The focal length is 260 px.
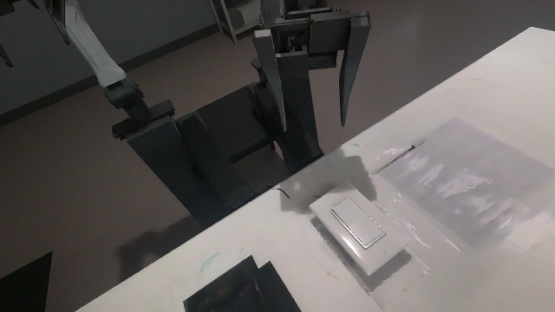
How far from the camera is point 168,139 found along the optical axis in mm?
840

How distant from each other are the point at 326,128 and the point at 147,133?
3.445 feet

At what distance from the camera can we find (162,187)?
60.88 inches

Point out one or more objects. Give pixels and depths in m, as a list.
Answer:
- white switch rocker [362, 232]: 0.309 m

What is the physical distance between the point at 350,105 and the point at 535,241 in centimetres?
145.9

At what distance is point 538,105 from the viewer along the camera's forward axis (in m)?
0.415

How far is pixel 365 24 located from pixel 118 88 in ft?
2.260

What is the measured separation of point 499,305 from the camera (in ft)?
0.855

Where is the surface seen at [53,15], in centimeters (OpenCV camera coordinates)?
(-31.0, -19.5, 36.1)

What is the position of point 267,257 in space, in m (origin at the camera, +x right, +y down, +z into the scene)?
(-0.013, 0.134, 0.344)

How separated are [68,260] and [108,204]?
33.5 centimetres

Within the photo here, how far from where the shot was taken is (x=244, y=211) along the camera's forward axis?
0.400 m

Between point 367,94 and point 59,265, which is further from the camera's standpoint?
point 367,94

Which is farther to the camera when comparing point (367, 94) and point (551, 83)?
point (367, 94)

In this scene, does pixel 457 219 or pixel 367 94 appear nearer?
pixel 457 219

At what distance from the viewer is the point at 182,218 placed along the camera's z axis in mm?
1362

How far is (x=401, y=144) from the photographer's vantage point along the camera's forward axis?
1.384 feet

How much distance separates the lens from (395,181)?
379mm
